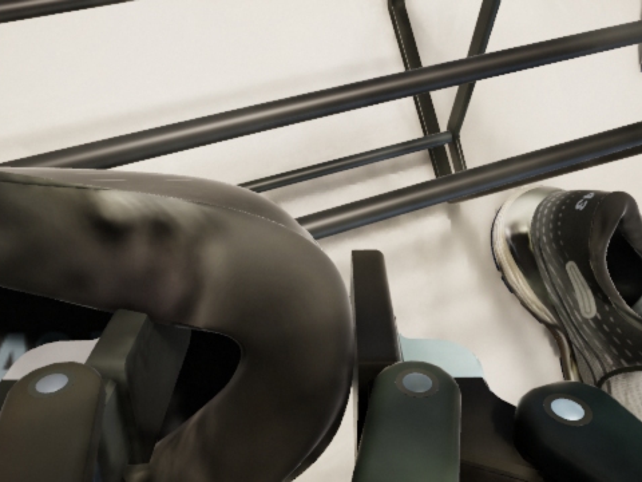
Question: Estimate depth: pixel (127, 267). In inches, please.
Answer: Depth: 3.9 in.

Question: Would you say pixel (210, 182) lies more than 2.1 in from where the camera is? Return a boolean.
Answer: True

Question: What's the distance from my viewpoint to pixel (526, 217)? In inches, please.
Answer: That's 18.1 in.

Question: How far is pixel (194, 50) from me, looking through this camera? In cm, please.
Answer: Close to 44.5 cm.

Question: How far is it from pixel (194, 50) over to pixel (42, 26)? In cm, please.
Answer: Looks like 10.3 cm.

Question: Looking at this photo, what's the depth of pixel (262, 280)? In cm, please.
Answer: 9.2 cm from the camera.

